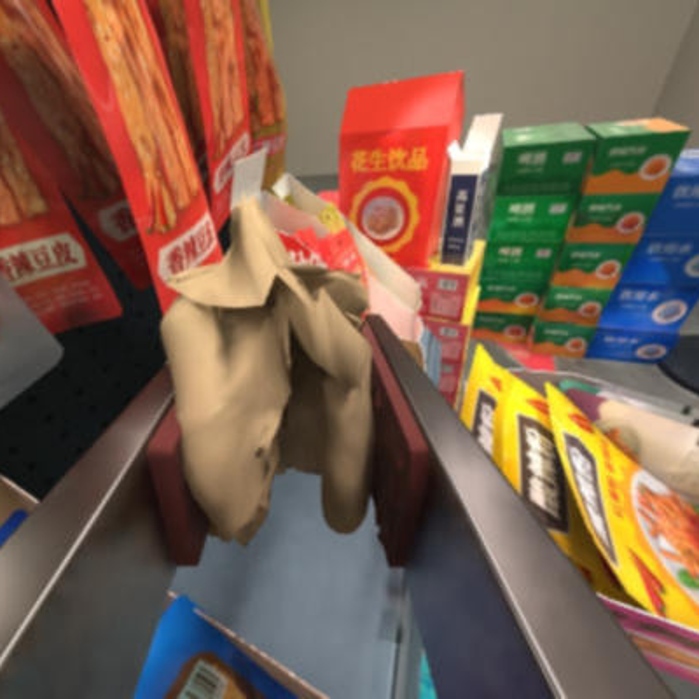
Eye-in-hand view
Operator: Must the end effector translate rightward to align with the yellow packet at (656, 565)?
Robot: yep
Operator: Which direction along the image's vertical axis must the gripper shift to point at the yellow packet at (656, 565)?
Robot: down
Operator: How far must the jaws travel forward to reach the level of the yellow packet at (656, 565), in m?
Robot: 0.048 meters
